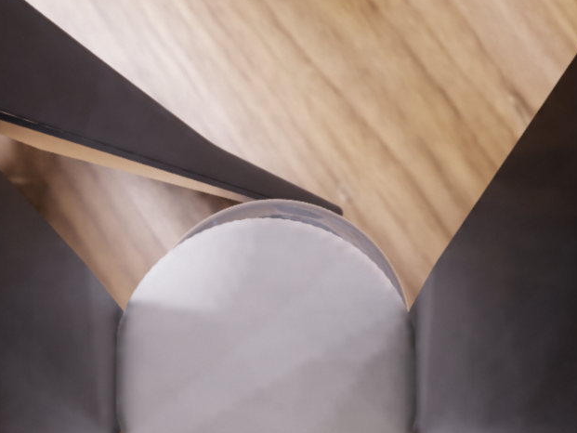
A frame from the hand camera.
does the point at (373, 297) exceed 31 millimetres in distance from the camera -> yep
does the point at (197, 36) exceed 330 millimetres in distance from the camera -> nope
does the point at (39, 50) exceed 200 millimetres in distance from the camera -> nope
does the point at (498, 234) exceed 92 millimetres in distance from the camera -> nope
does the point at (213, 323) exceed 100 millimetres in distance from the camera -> nope
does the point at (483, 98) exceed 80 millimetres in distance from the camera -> yep
